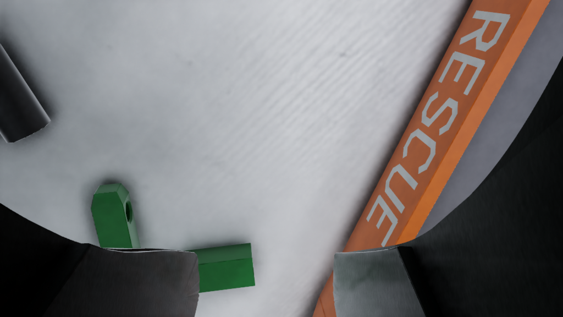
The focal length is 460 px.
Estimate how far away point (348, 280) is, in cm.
9.7
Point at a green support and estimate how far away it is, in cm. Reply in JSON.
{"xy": [117, 212], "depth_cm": 17.5}
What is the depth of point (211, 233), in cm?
19.7
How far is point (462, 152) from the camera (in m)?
0.15
